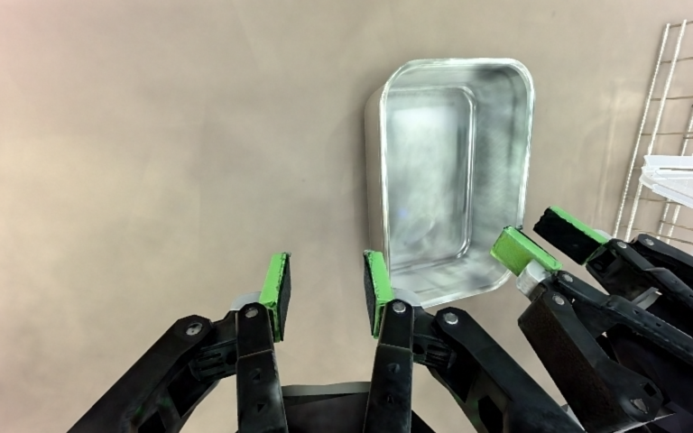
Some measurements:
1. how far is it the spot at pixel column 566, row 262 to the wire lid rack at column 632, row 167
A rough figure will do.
Approximately 0.14 m.
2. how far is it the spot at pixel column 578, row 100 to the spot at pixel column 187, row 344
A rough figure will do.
Approximately 0.40 m.
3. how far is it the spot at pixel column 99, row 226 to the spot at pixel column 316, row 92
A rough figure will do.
Approximately 0.18 m.
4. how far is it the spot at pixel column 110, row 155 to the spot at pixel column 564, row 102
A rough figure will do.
Approximately 0.40 m.
